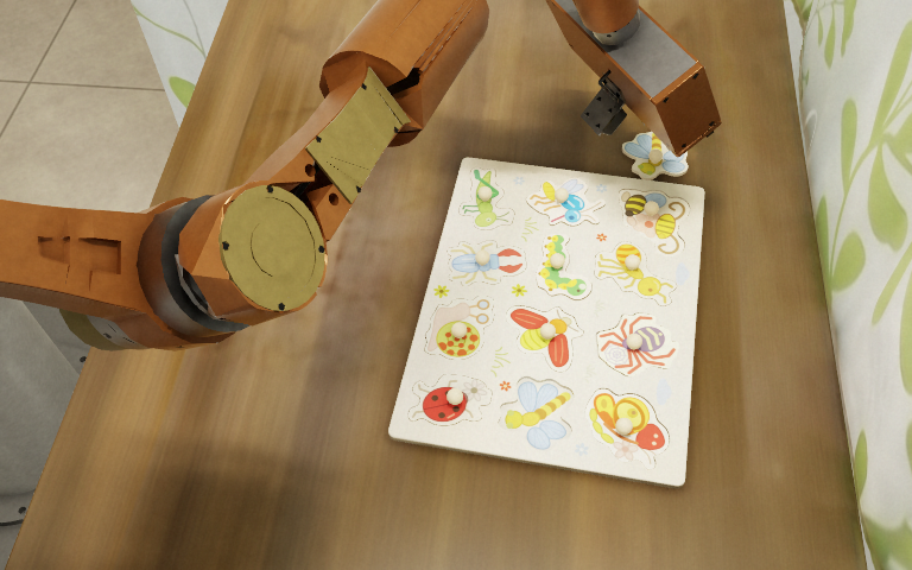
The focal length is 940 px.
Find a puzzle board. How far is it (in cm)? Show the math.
Pixel: (529, 428)
Endpoints: (425, 294), (694, 338)
Span in pixels = √((694 − 425)² + (338 − 294)²) = 273 px
Physical span ≈ 22.3 cm
Depth = focal length × physical span ÷ span in pixels = 940 × 22.3 ÷ 273 = 76.8 cm
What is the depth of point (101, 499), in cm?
69.8
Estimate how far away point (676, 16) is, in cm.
100.9
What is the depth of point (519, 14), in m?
1.017
